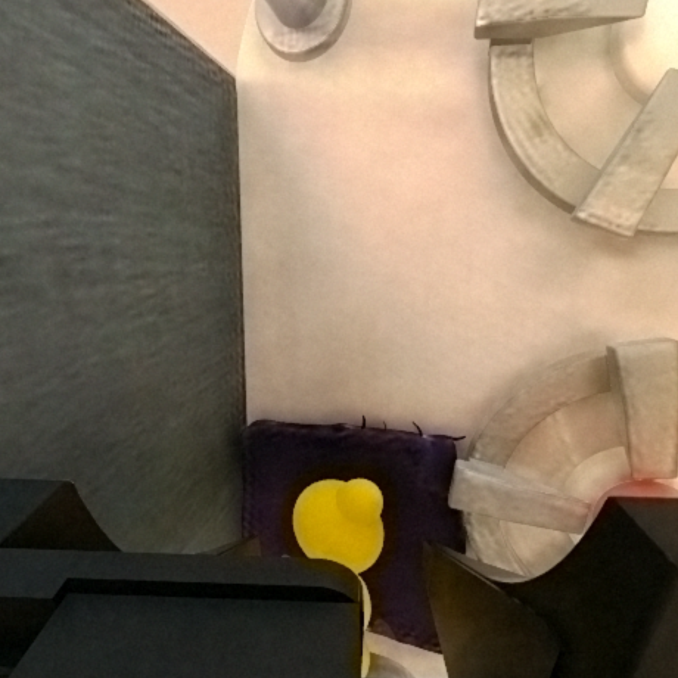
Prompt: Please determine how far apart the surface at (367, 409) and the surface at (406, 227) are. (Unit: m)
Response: 0.083 metres

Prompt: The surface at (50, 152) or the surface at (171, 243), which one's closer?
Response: The surface at (50, 152)

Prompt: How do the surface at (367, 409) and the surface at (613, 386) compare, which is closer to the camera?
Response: The surface at (613, 386)

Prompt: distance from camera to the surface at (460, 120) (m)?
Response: 0.146 metres

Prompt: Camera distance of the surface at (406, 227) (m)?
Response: 0.158 metres

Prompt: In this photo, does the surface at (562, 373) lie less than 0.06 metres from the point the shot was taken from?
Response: No

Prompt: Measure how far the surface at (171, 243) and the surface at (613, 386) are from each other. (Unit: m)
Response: 0.166 metres

